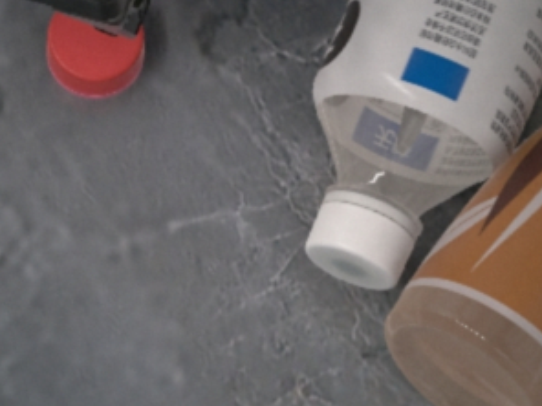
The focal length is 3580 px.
The surface at 244,363 lies at roughly 1081 millimetres from the camera.
Seen from the camera, the surface at 301,83 lies at a depth of 1110 millimetres.
The actual distance between the surface at 282,112 and the surface at 13,352 is close to 113 millimetres.
The plastic bottle near 511,258 and the surface at 301,83 are 114 millimetres apart.
